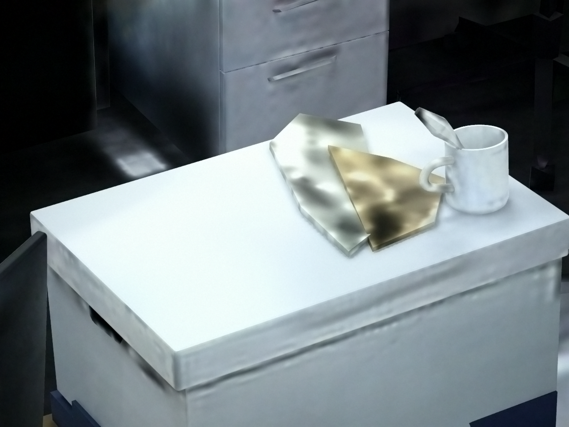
**Could you estimate how far the grey spoon at pixel <438, 130> is from the camera (feet)?**
7.7

**How far off is the white mug at pixel <482, 159> from whoever took this picture (feet)?**
7.8

**Range to the surface at <367, 223> (feet)?**
7.8

**How far apart are the grey spoon at pixel <438, 130> and the mottled grey sheet at pixel <324, 186> in real space, point to point (feet)?**
0.6

**Camera distance of the surface at <431, 157> (feet)?**
8.3

**What depth does the camera see the mottled grey sheet at pixel <324, 186> at (feet)?**
8.0

